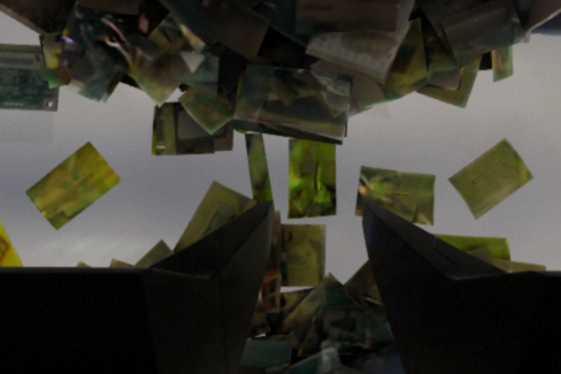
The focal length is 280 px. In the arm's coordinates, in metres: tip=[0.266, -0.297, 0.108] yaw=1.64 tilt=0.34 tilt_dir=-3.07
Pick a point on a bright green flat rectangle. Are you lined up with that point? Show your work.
Bright green flat rectangle: at (319, 188)
Spot straight below the gripper: (314, 200)
Error right in the image ≈ 0.001 m
Error up in the image ≈ 0.007 m
Image right, in the arm's axes = (cos(yaw), sin(yaw)) = (cos(1.64), sin(1.64)) = (-0.069, 0.998)
Image up, in the arm's axes = (-sin(yaw), cos(yaw)) = (-0.998, -0.069)
Move = error right × image right + error up × image up = 0.001 × (-0.069, 0.998) + 0.007 × (-0.998, -0.069) = (-0.007, 0.001) m
Goal = tip + move = (0.266, -0.297) + (-0.007, 0.001) = (0.259, -0.296) m
Length of the move = √((-0.007)² + 0.001²) = 0.007 m
Lined up (within 0.02 m)? 0.007 < 0.02, so yes
